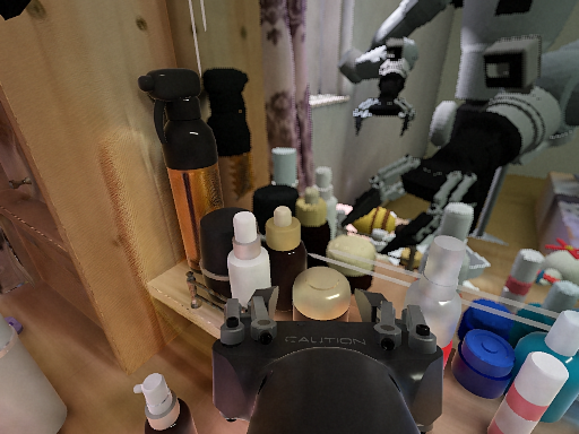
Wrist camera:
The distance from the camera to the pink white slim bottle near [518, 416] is 15.5cm.
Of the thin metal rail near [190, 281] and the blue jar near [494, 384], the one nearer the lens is the blue jar.
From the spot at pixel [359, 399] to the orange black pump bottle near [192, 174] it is 24.1cm.
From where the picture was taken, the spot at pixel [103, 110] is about 23.7cm away.
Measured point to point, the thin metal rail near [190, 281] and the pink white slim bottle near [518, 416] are 24.7cm apart.
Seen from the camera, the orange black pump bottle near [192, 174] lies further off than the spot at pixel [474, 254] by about 7.1cm.
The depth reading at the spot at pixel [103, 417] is 28.5cm.
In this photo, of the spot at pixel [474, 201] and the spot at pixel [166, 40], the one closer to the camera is the spot at pixel [474, 201].
